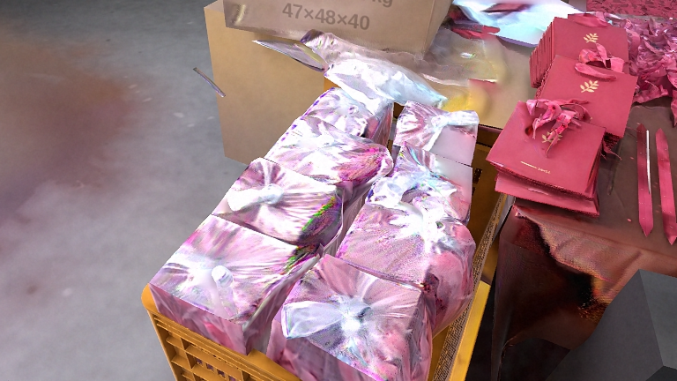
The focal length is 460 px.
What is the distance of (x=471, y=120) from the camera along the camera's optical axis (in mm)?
845

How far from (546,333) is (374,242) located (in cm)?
34.9

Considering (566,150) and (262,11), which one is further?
(262,11)

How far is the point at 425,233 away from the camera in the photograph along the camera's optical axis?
24.65 inches

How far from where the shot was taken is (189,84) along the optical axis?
184.5cm

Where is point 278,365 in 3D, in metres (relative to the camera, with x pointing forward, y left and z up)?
(0.587, 0.076, -0.225)

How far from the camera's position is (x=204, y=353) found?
2.265 ft

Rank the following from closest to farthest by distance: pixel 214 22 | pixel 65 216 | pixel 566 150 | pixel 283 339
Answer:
pixel 283 339
pixel 566 150
pixel 214 22
pixel 65 216

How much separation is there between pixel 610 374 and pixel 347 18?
0.82 metres

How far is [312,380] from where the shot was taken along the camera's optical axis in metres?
0.56

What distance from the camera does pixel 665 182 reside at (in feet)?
2.41

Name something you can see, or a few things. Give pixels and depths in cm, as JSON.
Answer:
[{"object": "plastic bag", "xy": [340, 66], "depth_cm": 98.6}]

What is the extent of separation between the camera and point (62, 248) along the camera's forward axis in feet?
3.98

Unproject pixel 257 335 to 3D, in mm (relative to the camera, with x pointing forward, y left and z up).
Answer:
(596, 105, -189)

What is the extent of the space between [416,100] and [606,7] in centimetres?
75.2

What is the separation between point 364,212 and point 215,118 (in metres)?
1.16

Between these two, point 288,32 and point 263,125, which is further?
point 263,125

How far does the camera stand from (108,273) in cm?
116.5
